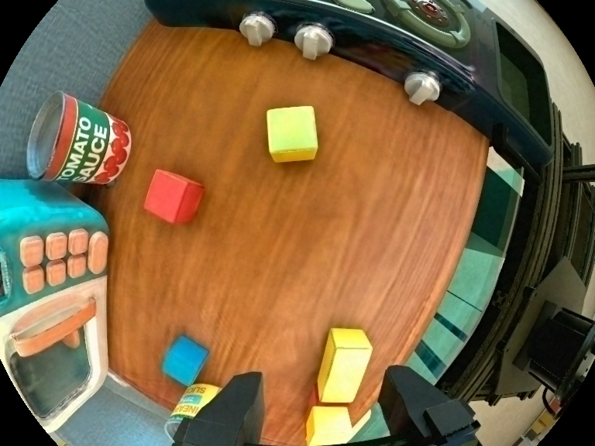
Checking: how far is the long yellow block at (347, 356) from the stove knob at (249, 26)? 254 mm
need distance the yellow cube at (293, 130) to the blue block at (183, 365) 191 mm
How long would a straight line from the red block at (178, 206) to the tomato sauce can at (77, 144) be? 95 mm
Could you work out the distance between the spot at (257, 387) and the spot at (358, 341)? 102 mm
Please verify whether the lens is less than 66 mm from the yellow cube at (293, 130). no
